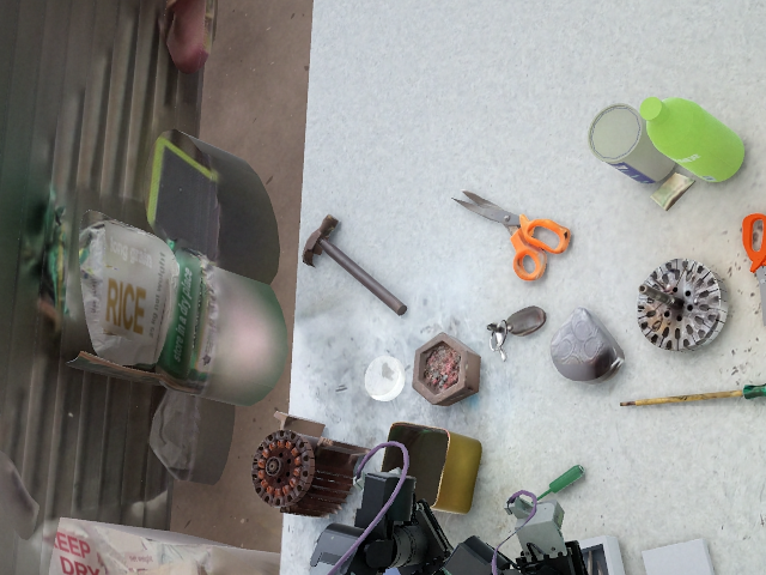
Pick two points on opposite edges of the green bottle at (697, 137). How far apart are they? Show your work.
Actual size ≈ 8.1 cm
Edge pixels: (678, 164), (714, 116)
Size in the image = √((714 − 678)² + (164 − 116)²) = 60 px
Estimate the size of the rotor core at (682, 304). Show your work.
Actual size ≈ 13.6 cm
Edge pixels: (682, 258), (682, 353)
Size in the image = 353 − 258 = 95 px
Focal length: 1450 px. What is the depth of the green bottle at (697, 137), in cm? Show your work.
Depth = focal length × actual size ÷ size in the image = 1450 × 8.1 ÷ 60 = 195.8 cm
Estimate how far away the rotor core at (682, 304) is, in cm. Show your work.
Depth = focal length × actual size ÷ size in the image = 1450 × 13.6 ÷ 95 = 207.6 cm
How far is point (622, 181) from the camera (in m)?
2.181
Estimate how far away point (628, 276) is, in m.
2.138
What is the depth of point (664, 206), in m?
2.123
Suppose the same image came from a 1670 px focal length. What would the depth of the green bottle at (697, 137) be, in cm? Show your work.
Depth = focal length × actual size ÷ size in the image = 1670 × 8.1 ÷ 60 = 225.4 cm
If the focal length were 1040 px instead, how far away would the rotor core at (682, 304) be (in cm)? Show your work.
Depth = focal length × actual size ÷ size in the image = 1040 × 13.6 ÷ 95 = 148.9 cm
